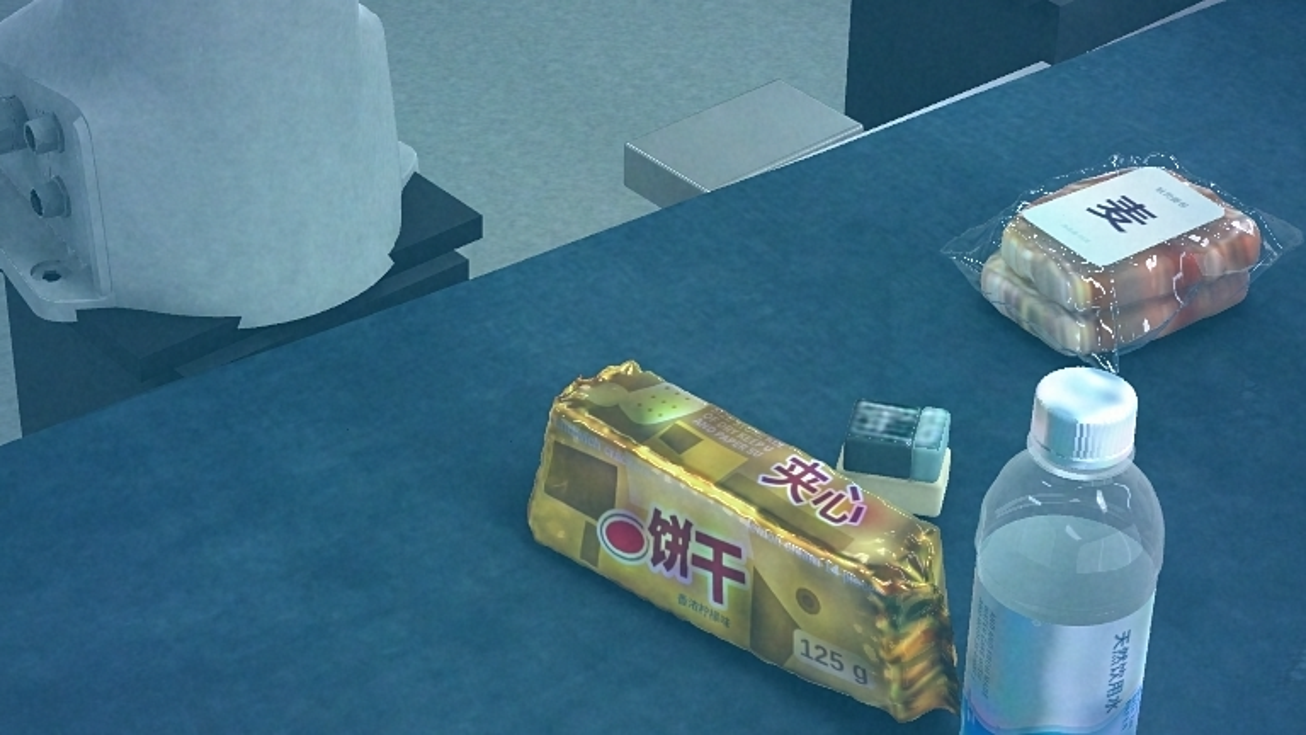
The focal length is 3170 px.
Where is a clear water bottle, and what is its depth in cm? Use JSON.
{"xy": [1058, 594], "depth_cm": 95.5}
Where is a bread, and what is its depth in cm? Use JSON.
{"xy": [1118, 293], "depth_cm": 124.2}
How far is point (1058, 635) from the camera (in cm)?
96.5
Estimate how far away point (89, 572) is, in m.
1.138
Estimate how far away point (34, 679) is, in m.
1.088
